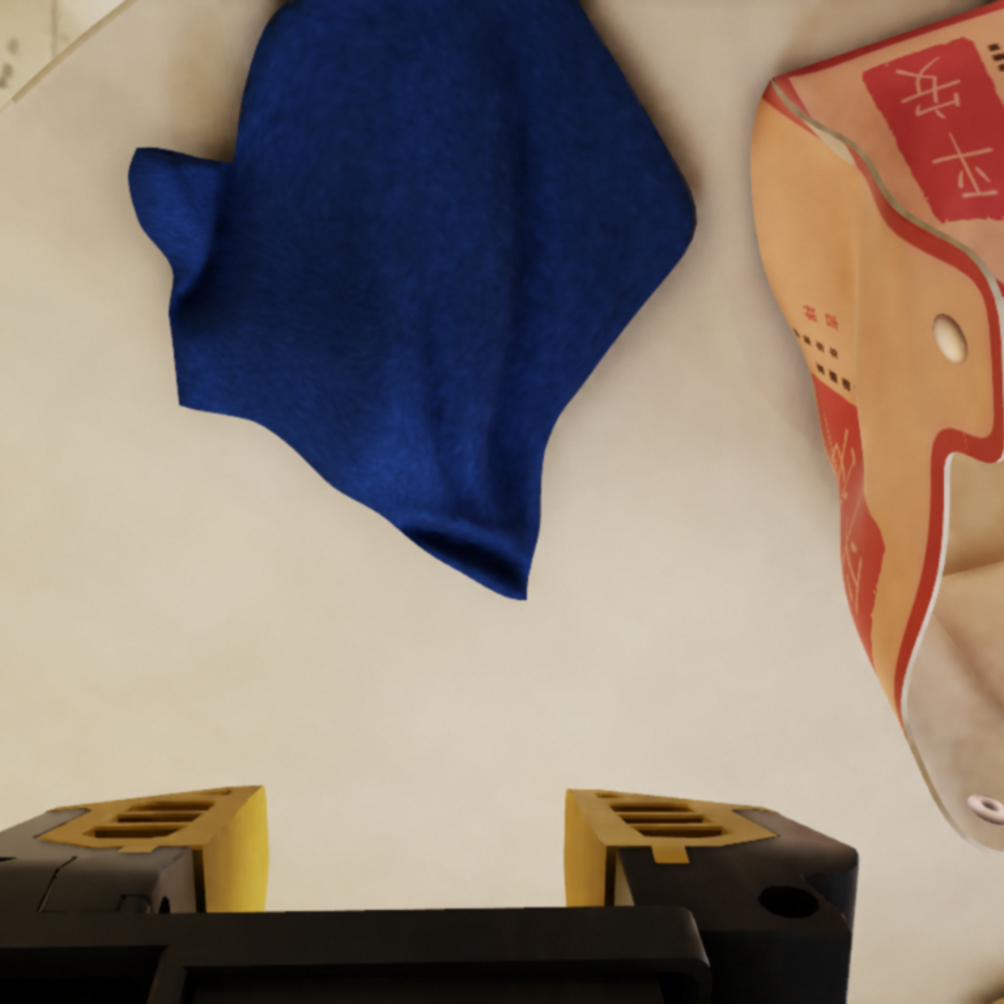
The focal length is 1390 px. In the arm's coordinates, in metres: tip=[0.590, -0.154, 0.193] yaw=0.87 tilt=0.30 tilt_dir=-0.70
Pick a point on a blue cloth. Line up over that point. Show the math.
Blue cloth: pixel (315, 284)
Where the gripper would land: (427, 290)
Error right in the picture ≈ -0.031 m
Error up in the picture ≈ 0.003 m
Picture right, in the arm's axes = (cos(yaw), sin(yaw)) = (cos(0.87), sin(0.87)) = (0.645, 0.764)
Picture up, in the arm's axes = (-sin(yaw), cos(yaw)) = (-0.764, 0.645)
Move = error right · picture right + error up · picture up = -0.031 · (0.645, 0.764) + 0.003 · (-0.764, 0.645) = (-0.022, -0.022) m
Goal = tip + move = (0.590, -0.154) + (-0.022, -0.022) = (0.568, -0.176) m
Length of the move = √((-0.022)² + (-0.022)²) = 0.031 m
Lined up before the move (within 0.02 m)? 0.031 ≥ 0.02, so no
